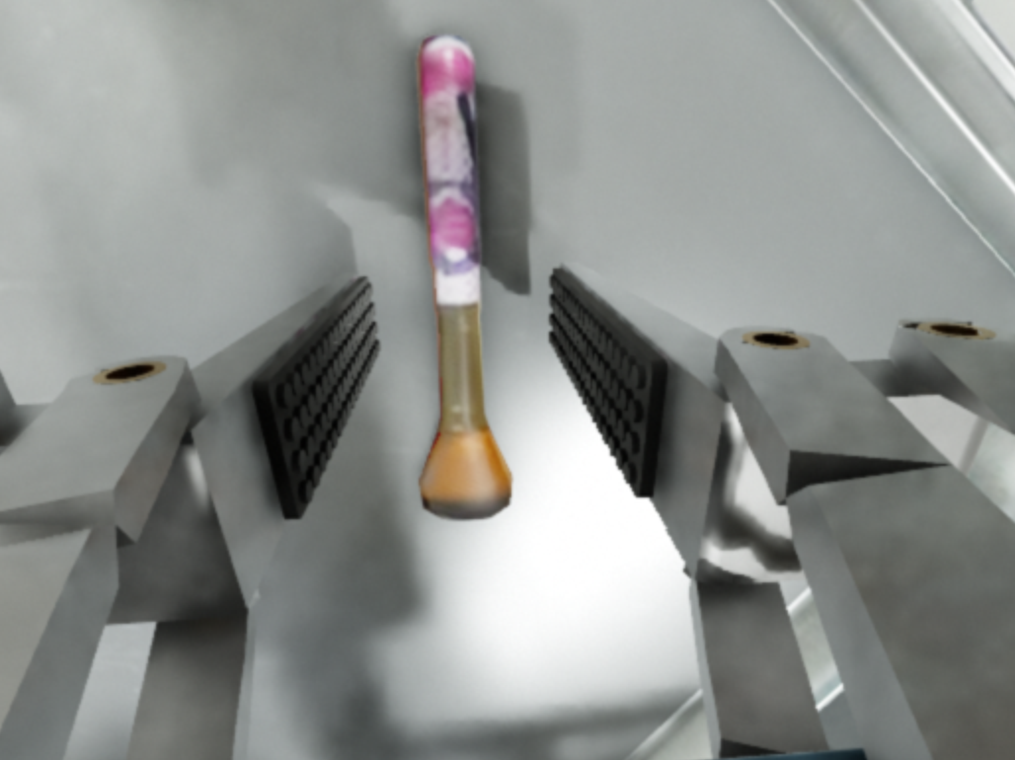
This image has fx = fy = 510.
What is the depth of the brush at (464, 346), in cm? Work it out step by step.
Real span ≈ 14.2 cm
Edges: (463, 37), (466, 521)
Apparent span = √((466 - 463)² + (521 - 37)²) = 484 px
Depth = focal length × real span / apparent span = 510 × 14.2 / 484 = 15.0 cm
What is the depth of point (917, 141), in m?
0.15
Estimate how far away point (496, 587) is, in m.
0.18
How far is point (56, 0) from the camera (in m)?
0.14
